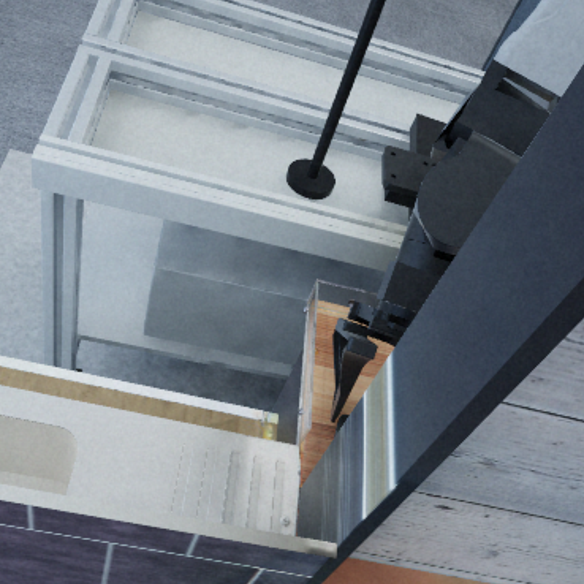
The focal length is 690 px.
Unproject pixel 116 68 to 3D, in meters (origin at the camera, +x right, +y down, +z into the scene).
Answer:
(-0.208, -0.261, 0.843)

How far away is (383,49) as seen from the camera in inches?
40.76

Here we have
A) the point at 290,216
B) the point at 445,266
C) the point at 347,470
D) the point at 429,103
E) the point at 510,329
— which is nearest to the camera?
the point at 510,329

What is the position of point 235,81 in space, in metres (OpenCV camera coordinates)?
(-0.070, -0.257, 0.878)

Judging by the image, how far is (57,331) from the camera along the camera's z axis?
961mm

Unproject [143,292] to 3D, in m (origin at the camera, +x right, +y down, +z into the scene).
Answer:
(-0.236, 0.002, 1.095)

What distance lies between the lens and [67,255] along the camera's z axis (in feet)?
2.73

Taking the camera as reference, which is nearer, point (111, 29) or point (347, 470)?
point (347, 470)

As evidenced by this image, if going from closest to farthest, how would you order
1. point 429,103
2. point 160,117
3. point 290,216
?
point 290,216 → point 160,117 → point 429,103

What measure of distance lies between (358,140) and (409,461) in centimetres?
65.0

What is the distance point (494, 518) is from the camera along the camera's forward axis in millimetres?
436

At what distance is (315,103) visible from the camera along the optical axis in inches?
35.29

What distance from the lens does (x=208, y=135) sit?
0.86 metres

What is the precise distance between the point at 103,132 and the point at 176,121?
94 millimetres

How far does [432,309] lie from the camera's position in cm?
34.9

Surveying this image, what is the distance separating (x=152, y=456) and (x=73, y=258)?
0.40 m

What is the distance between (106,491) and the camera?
0.49 meters

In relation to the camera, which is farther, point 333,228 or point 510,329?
point 333,228

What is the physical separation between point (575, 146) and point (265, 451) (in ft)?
1.19

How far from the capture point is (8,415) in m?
0.50

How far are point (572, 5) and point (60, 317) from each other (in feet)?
2.35

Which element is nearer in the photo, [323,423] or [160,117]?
[323,423]

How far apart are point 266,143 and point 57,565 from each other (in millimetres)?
583
